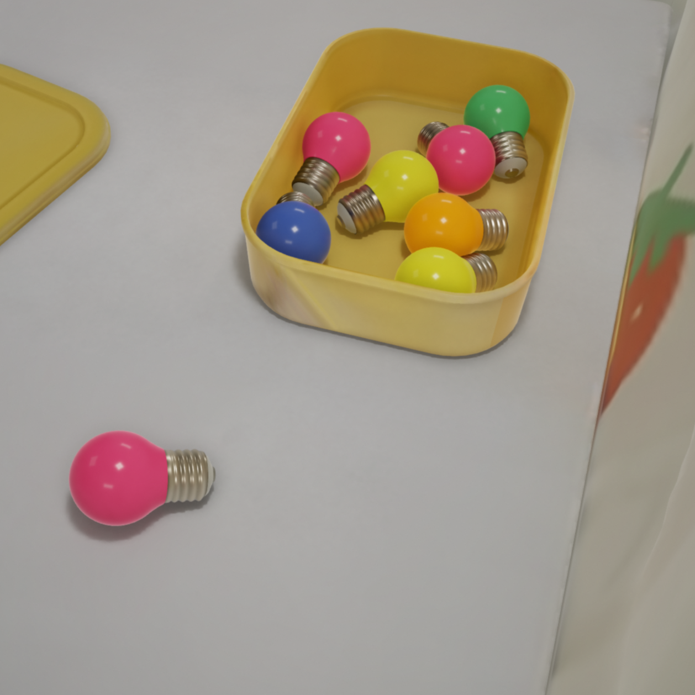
the yellow light bulb near (385,189) distance from lens - 56.3 cm
pixel (536,94) depth beyond the pink light bulb near (131,480) - 22.0 cm
pixel (267,288) depth estimate - 52.4 cm
